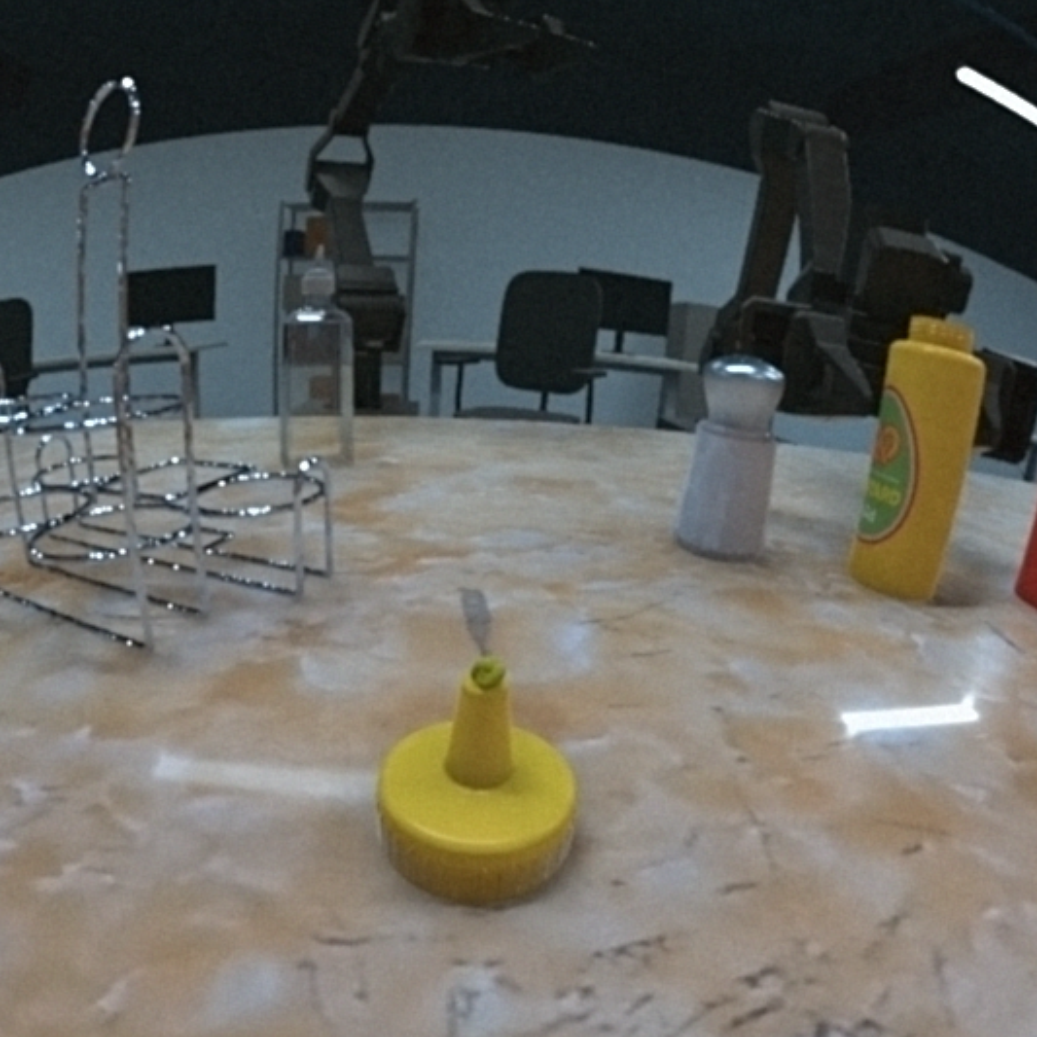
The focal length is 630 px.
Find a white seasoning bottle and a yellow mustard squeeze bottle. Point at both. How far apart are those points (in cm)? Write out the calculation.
White seasoning bottle: pixel (742, 489), depth ≈ 26.5 cm
Yellow mustard squeeze bottle: pixel (915, 506), depth ≈ 24.0 cm
Offset across the image ≈ 7.6 cm
Depth offset = 26.5 - 24.0 = 2.5 cm
Distance = √(offset across the image² + depth offset²) = √(7.6² + 2.5²) = 8.0 cm
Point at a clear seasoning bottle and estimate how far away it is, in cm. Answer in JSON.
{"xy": [321, 380], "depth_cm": 36.1}
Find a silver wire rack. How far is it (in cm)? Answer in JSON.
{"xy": [100, 485], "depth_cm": 21.8}
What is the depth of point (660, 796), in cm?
13.4
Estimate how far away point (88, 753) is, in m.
0.12
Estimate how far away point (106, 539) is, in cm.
25.0
